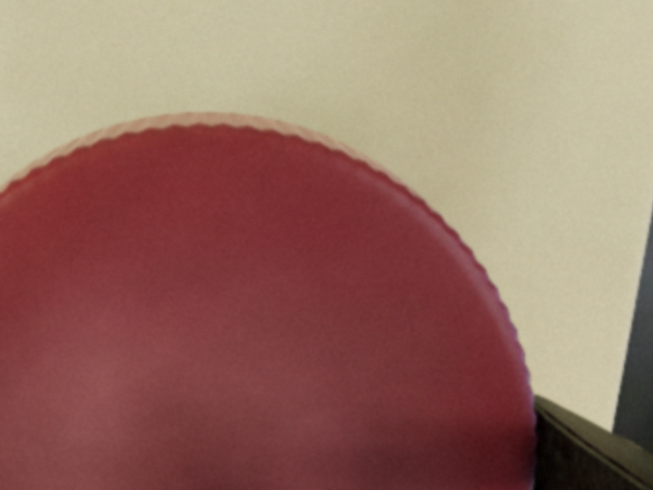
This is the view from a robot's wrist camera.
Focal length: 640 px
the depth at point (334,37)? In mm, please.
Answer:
174 millimetres
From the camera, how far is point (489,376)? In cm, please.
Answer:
9.0 centimetres
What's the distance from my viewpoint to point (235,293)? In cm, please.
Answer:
8.2 centimetres
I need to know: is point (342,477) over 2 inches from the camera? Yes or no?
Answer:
yes
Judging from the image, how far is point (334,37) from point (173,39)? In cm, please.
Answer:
4.3 centimetres
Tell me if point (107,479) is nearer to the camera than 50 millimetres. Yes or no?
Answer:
no
